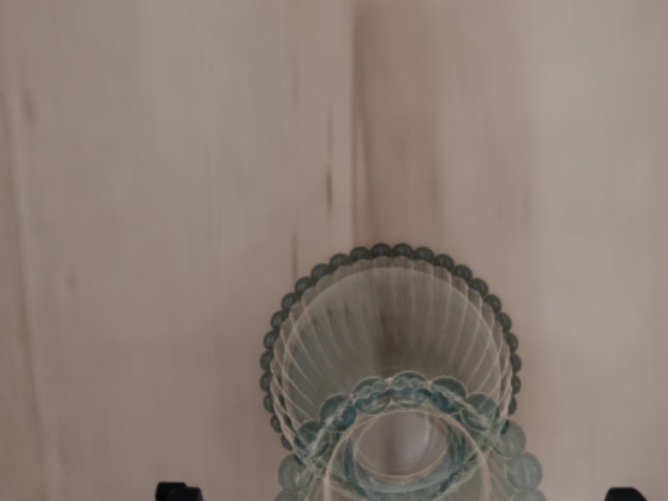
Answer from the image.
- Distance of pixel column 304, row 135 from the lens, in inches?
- ~7.6in
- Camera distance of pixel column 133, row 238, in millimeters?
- ~197mm
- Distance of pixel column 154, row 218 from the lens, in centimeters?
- ~19.6cm
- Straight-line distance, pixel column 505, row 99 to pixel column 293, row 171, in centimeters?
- ~5.9cm
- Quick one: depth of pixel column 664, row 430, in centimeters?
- ~19.4cm
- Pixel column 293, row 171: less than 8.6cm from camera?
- No
